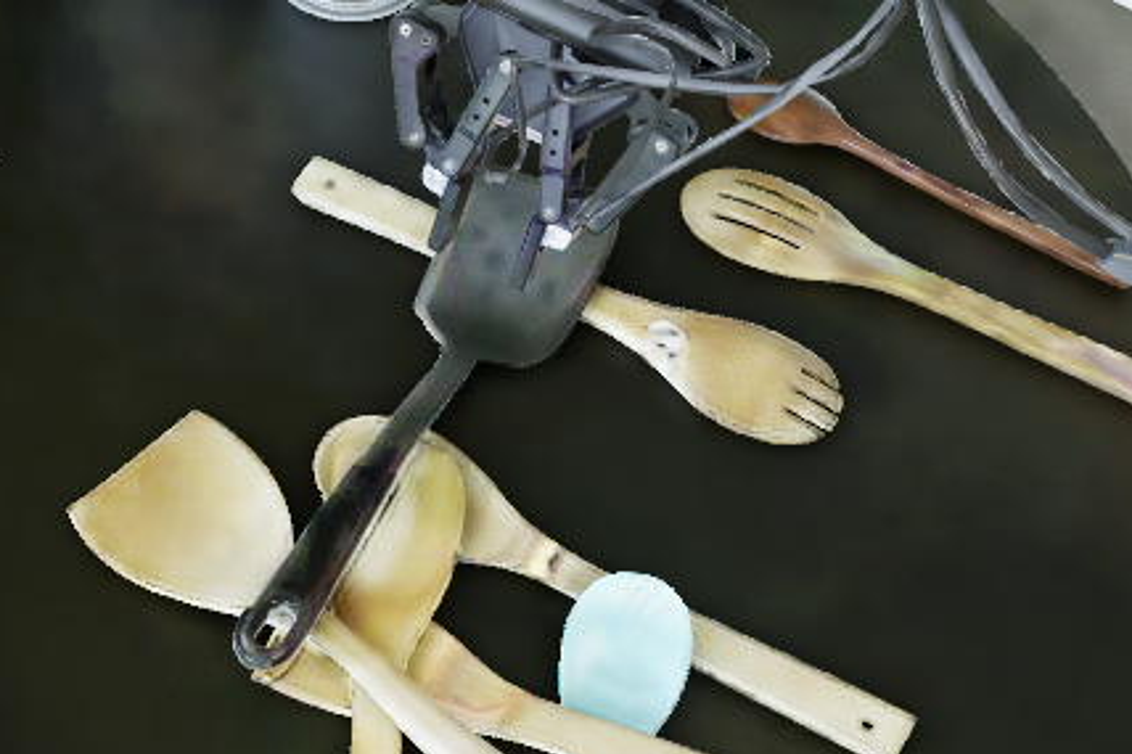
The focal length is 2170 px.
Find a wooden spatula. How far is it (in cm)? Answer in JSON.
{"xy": [202, 535], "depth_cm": 100.8}
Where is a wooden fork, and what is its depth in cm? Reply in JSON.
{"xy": [752, 363], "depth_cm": 106.5}
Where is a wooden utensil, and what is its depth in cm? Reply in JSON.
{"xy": [837, 705], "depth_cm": 96.8}
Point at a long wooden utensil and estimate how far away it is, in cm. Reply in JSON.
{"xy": [559, 731], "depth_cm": 95.1}
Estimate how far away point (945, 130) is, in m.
1.159
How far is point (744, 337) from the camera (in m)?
1.075
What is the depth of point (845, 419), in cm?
106.2
